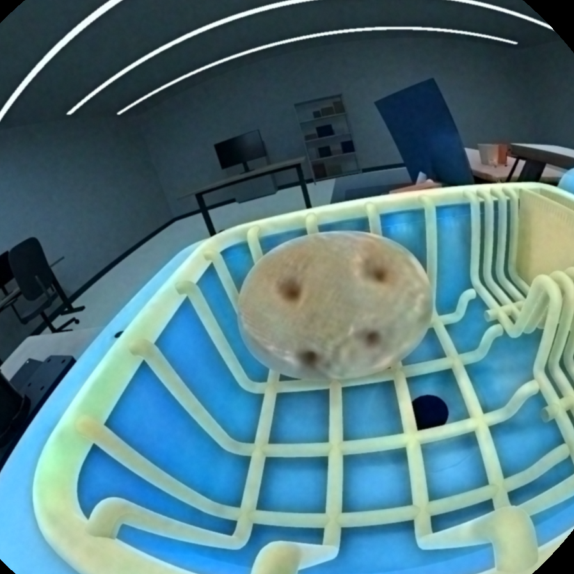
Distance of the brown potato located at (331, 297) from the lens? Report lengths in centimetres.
8 centimeters
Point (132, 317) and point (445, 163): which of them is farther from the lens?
point (445, 163)
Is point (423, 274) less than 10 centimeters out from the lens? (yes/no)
yes
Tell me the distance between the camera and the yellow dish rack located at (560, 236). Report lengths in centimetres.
6 centimeters
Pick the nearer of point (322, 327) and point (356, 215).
point (322, 327)
